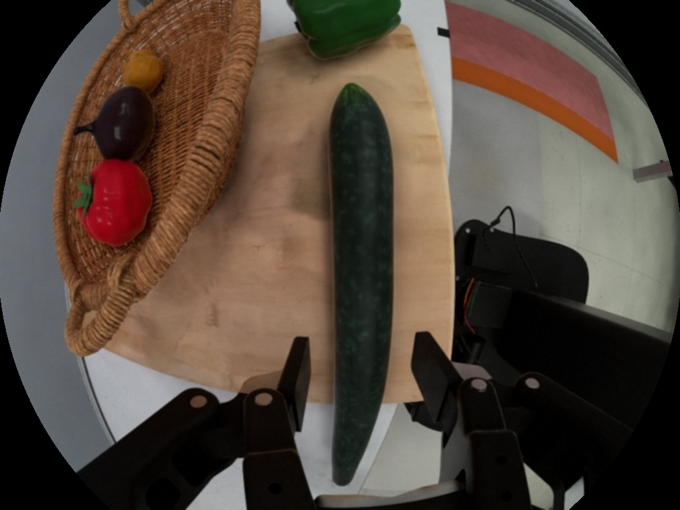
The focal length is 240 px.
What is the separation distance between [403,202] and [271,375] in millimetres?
138

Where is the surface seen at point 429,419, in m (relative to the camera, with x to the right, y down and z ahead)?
(0.215, 0.396, 0.445)

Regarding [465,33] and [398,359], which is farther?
[465,33]

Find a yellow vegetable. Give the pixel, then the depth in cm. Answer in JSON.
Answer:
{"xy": [150, 75], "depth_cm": 14.5}

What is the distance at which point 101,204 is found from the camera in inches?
4.62

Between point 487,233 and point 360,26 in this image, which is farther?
point 487,233

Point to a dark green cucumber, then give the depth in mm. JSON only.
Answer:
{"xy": [372, 274], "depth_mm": 126}

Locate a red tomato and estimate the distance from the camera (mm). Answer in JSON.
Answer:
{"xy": [114, 197], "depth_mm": 124}

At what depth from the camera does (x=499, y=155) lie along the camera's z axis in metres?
0.619

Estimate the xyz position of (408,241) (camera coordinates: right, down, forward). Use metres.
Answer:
(0.048, -0.010, 0.162)

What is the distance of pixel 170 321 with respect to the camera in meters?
0.192

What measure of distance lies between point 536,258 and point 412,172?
513 mm

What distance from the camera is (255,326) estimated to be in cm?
17.9

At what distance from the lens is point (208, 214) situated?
0.180m

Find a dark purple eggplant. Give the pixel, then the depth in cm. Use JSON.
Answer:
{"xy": [130, 128], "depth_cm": 13.0}

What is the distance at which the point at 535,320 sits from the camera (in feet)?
1.078

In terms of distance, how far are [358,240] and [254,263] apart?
94 mm

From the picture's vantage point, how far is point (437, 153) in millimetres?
156

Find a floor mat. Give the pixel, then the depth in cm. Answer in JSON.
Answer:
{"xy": [522, 60], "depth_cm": 56.0}

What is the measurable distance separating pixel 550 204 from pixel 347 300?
919 mm

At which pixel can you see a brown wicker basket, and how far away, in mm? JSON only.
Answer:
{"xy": [212, 156], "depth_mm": 88}

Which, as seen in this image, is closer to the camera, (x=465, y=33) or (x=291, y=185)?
(x=291, y=185)

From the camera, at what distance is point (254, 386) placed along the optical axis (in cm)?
6.5
